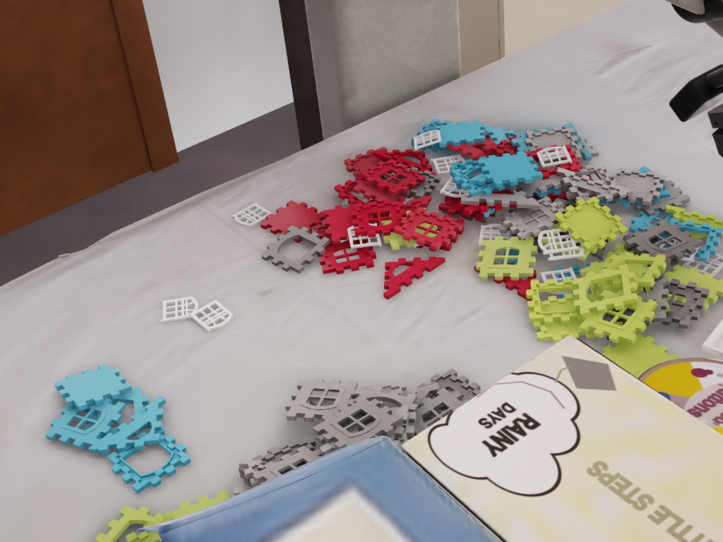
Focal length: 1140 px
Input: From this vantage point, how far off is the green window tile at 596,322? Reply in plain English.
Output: The depth is 0.949 meters.
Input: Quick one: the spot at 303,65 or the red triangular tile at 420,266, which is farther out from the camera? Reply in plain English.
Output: the spot at 303,65
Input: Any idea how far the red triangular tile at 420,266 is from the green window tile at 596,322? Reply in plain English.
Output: Approximately 0.183 meters.
